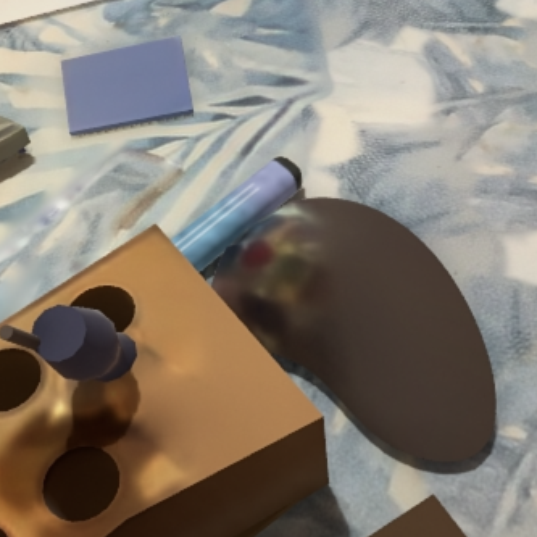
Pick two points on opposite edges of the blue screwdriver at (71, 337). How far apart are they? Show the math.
Real span ≈ 1.9 cm
Edges: (53, 367), (90, 308)
Span in pixels = √((90 − 53)² + (367 − 308)²) = 70 px
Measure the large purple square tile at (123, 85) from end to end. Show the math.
Real span ≈ 6.2 cm
Edges: (64, 97), (186, 74)
Span in pixels = √((186 − 64)² + (97 − 74)²) = 124 px
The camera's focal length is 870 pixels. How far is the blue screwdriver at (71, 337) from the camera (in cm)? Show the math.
Depth = focal length × real span ÷ span in pixels = 870 × 1.9 ÷ 70 = 23.6 cm
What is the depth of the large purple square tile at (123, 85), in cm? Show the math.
Depth = focal length × real span ÷ span in pixels = 870 × 6.2 ÷ 124 = 43.5 cm
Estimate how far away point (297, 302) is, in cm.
35.9
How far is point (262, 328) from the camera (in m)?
0.35
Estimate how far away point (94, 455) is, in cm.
27.2
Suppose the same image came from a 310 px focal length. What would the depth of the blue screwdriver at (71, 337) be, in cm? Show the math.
Depth = focal length × real span ÷ span in pixels = 310 × 1.9 ÷ 70 = 8.4 cm
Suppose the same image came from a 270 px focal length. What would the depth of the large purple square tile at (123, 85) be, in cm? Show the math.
Depth = focal length × real span ÷ span in pixels = 270 × 6.2 ÷ 124 = 13.5 cm
